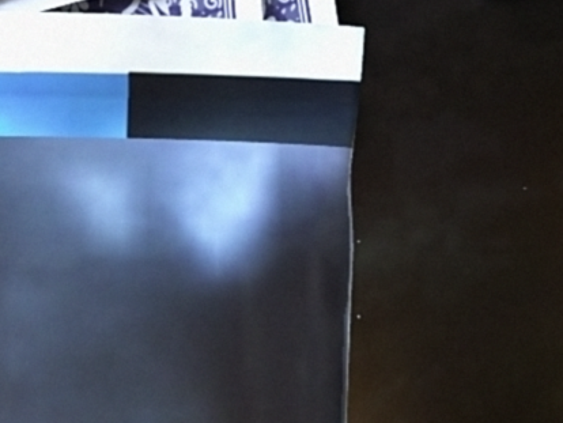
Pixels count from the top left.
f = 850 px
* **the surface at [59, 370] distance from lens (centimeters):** 7
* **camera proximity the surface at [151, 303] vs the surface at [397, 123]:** surface at [151, 303]
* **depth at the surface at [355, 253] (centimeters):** 16
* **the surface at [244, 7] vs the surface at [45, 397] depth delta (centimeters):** 8
